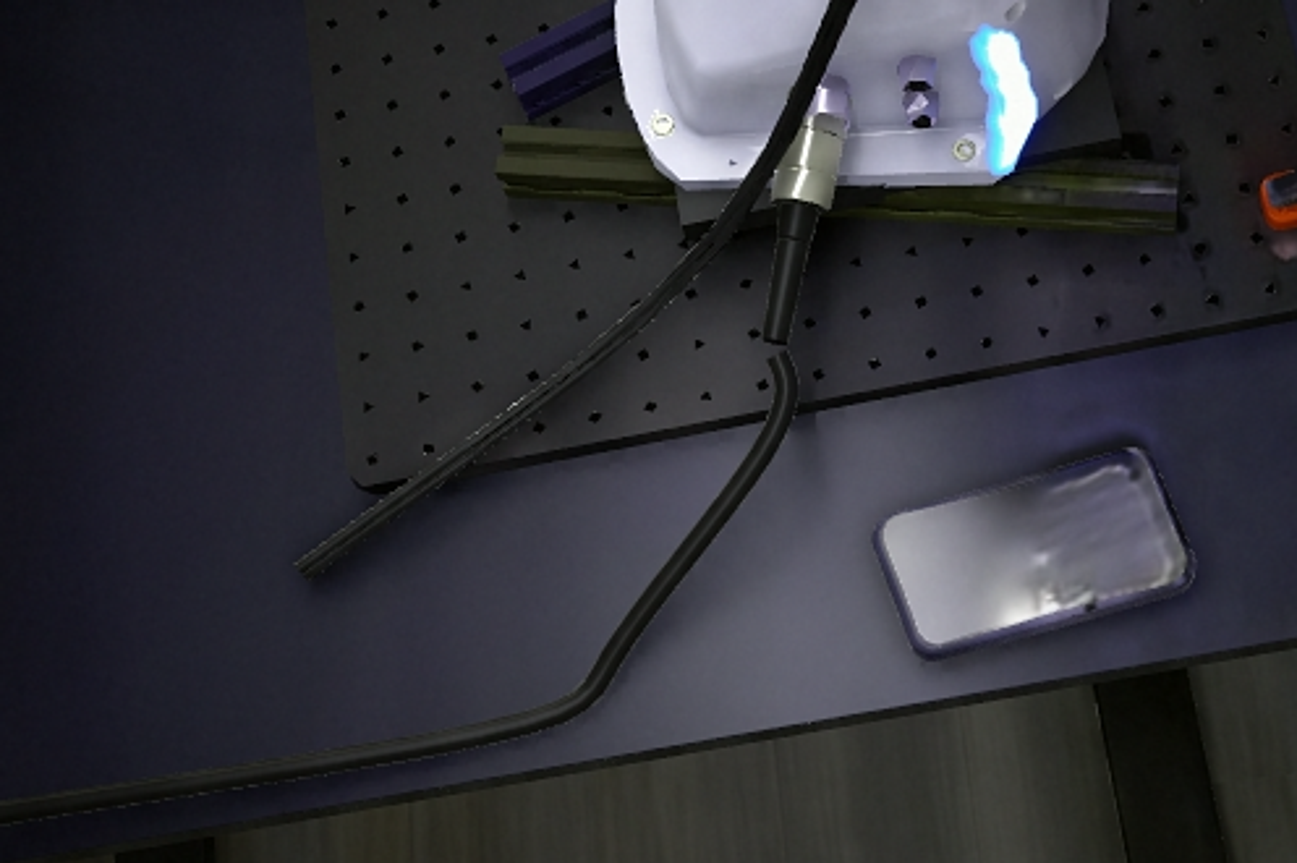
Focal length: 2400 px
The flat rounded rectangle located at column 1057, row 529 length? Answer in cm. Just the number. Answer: 12.6
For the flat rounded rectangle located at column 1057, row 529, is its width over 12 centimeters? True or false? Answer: false
